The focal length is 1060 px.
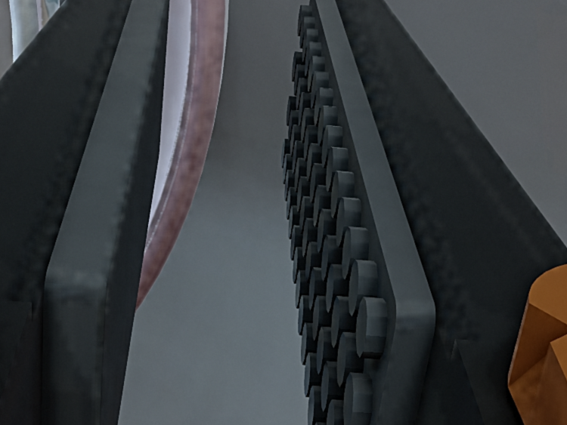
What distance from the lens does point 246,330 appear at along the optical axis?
0.228 metres

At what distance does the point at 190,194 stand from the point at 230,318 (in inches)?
4.19

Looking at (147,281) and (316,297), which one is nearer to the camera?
(316,297)

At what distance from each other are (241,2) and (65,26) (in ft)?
0.385

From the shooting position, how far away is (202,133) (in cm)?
12.0

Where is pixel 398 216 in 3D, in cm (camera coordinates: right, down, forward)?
(0.7, 0.0, 6.1)

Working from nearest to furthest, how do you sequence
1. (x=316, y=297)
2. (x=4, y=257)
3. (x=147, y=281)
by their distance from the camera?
(x=4, y=257)
(x=316, y=297)
(x=147, y=281)

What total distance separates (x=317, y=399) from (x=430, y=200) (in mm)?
18

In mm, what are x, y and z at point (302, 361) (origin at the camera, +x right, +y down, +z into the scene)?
(1, 11, 80)

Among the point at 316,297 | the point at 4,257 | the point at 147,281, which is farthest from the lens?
the point at 147,281

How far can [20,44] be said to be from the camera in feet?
0.363

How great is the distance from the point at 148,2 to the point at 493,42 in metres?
0.112

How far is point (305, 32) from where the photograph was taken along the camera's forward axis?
0.099 meters

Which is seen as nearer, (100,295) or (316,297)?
(100,295)

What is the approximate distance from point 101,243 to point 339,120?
0.029 meters

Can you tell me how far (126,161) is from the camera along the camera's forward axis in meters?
0.064

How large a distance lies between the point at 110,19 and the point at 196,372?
0.513ft

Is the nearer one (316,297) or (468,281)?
(468,281)

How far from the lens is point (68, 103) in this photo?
69mm

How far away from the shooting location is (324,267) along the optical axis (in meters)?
0.072

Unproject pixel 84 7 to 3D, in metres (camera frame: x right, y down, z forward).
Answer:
(-0.017, -0.017, 0.089)

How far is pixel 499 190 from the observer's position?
6.4 centimetres

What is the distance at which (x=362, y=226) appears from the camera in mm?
64
